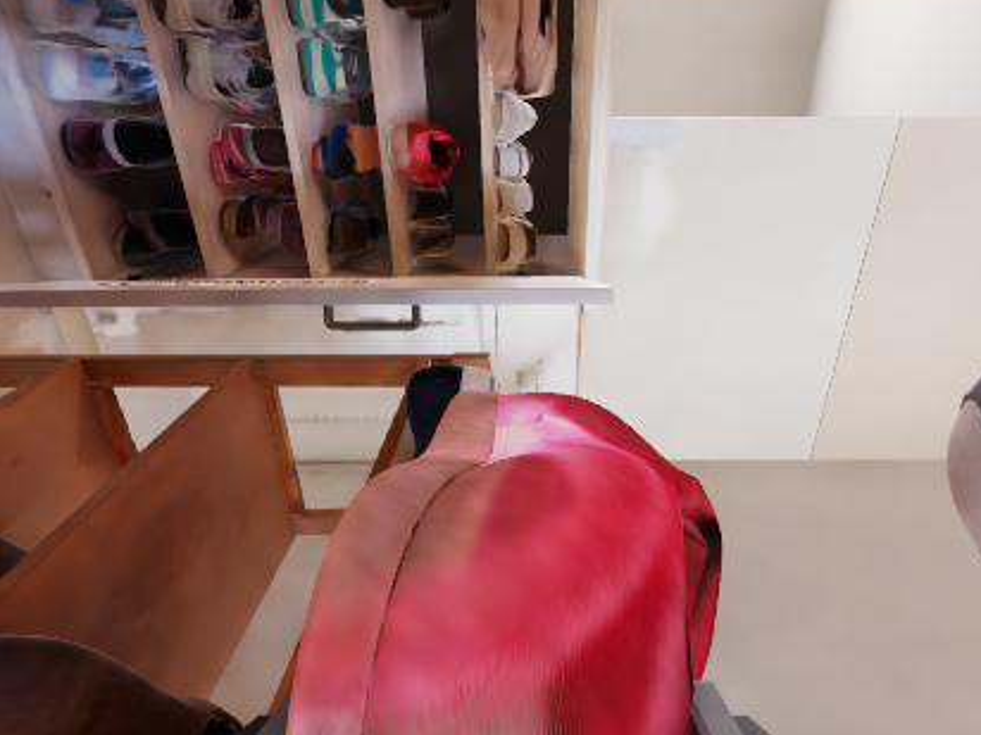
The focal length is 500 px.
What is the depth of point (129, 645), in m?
0.36
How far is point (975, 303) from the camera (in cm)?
92.1
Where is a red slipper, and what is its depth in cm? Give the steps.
Pixel: (536, 724)
Opposite edges: (290, 703), (689, 720)
Span in pixels = √((689 − 290)² + (720 − 703)²) = 399 px
Physical span ≈ 6.2 cm
Distance from the camera = focal length × physical span ÷ span in pixels = 500 × 6.2 ÷ 399 = 7.8 cm
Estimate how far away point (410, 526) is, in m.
0.09
